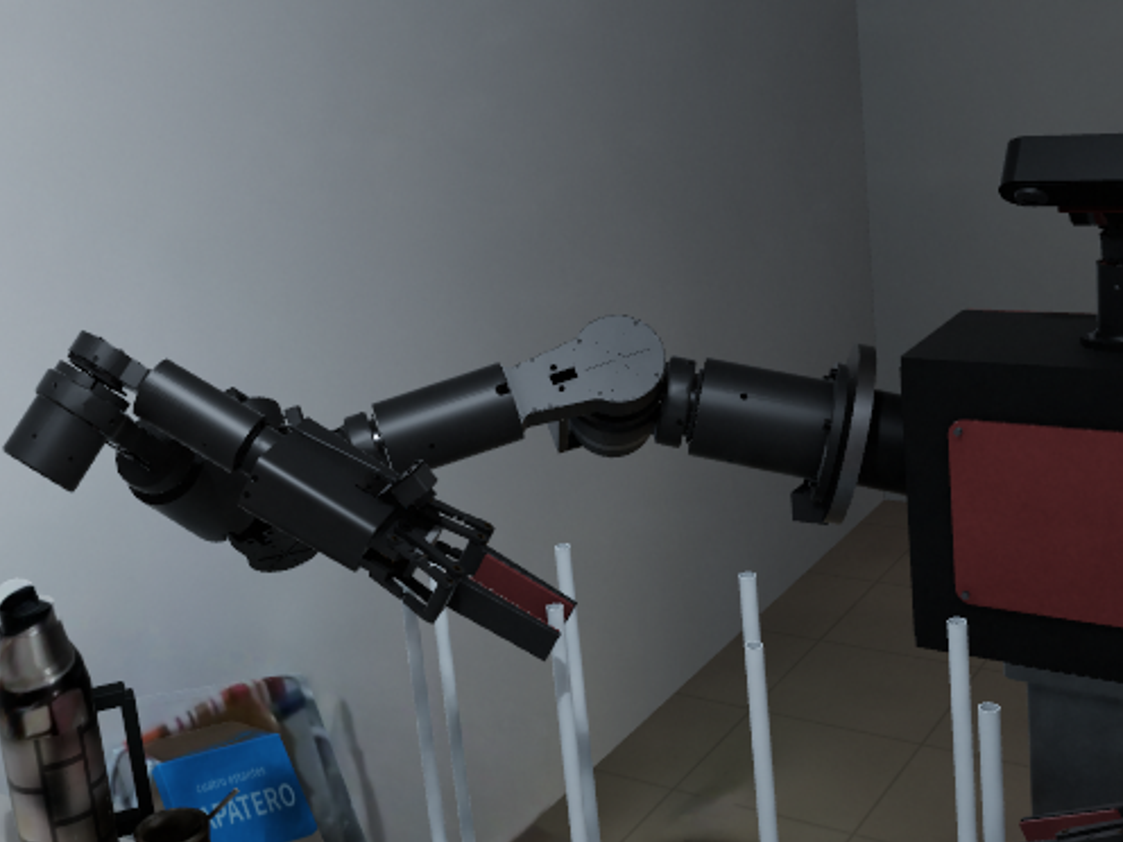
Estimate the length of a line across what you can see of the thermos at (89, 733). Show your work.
Actual size ≈ 14.3 cm
Edges: (0, 751), (139, 724)
Size in pixels = sqrt((139 - 0)^2 + (751 - 724)^2) = 142 px
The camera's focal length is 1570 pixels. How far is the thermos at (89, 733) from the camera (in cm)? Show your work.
Distance from the camera = focal length * actual size / size in pixels = 1570 * 14.3 / 142 = 158.1 cm
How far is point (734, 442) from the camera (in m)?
1.420
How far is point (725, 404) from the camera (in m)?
1.417
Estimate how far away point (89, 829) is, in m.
1.607
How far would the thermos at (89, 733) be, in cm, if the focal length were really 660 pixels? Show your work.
Distance from the camera = focal length * actual size / size in pixels = 660 * 14.3 / 142 = 66.5 cm
